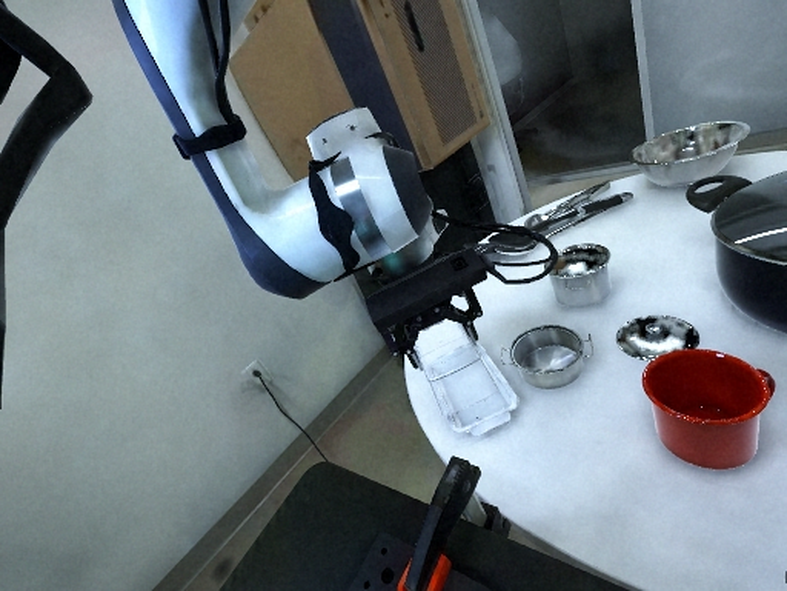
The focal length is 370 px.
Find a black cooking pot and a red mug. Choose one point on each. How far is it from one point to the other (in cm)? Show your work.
Black cooking pot: at (741, 277), depth ~ 43.6 cm
Red mug: at (713, 402), depth ~ 39.4 cm
Gap across the image ~ 15.2 cm
Depth gap = 43.6 - 39.4 = 4.2 cm
Straight-line distance = sqrt(gap across the image**2 + depth gap**2) = sqrt(15.2**2 + 4.2**2) = 15.8 cm
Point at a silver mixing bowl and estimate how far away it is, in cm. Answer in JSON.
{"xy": [687, 153], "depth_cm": 84.0}
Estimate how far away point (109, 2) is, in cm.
111.1
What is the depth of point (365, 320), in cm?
184.1
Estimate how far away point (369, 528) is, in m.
0.332
